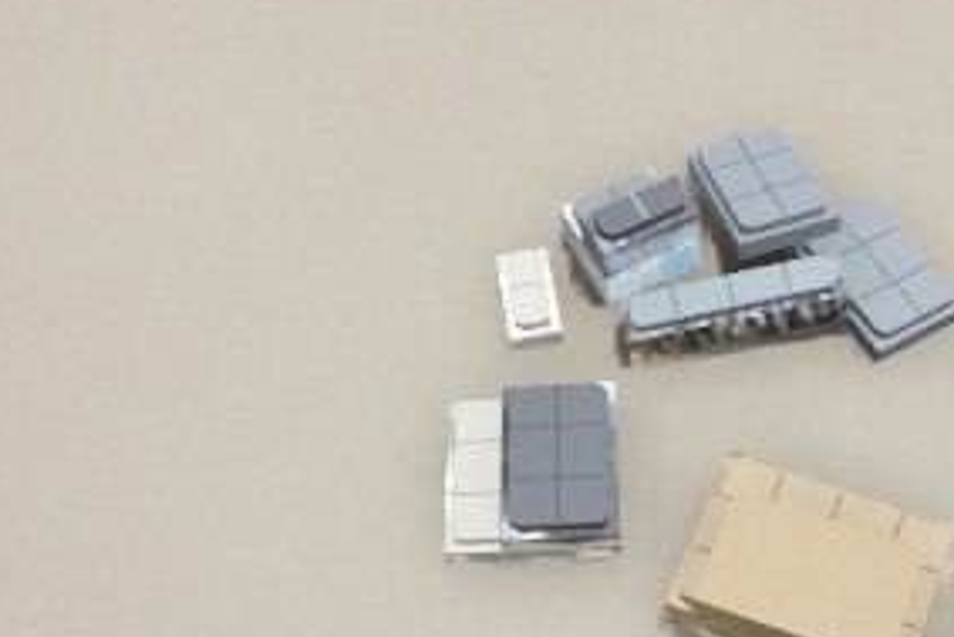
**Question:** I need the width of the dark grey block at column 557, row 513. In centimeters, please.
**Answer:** Maybe 1.5 cm.

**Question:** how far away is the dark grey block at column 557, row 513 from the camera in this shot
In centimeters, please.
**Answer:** It's roughly 17.0 cm from the lens.

